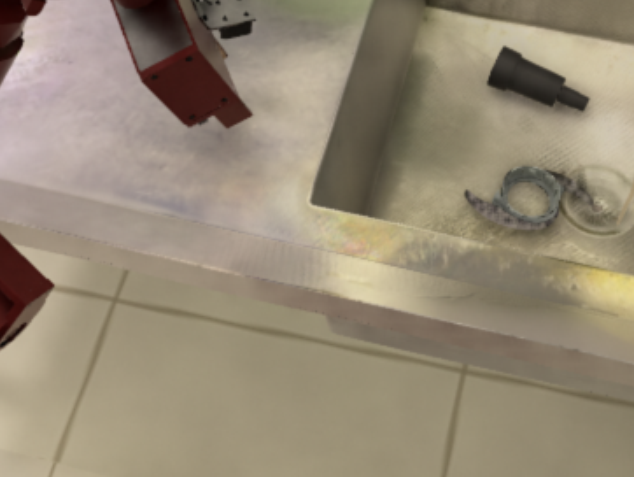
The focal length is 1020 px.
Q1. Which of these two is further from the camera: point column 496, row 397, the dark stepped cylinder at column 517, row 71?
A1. Point column 496, row 397 lies farther out.

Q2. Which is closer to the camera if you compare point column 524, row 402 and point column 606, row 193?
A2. point column 606, row 193

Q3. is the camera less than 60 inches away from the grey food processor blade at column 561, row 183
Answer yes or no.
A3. yes

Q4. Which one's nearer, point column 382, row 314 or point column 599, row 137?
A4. Looks like point column 382, row 314.

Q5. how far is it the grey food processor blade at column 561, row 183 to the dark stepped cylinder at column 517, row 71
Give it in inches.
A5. Straight line: 5.3 inches.

